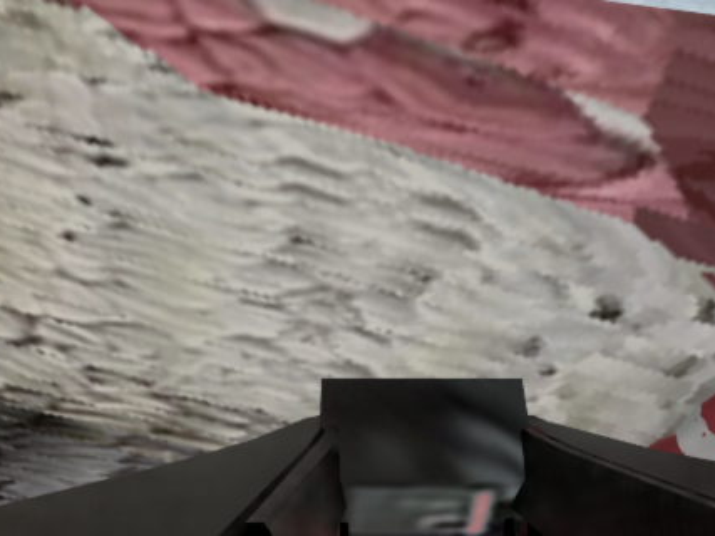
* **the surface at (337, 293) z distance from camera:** 5.4 inches
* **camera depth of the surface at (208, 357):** 5.8 inches
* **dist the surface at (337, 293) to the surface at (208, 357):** 1.1 inches
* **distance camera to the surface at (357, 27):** 4.3 inches
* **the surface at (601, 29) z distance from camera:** 4.3 inches
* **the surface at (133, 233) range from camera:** 5.2 inches
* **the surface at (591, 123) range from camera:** 4.6 inches
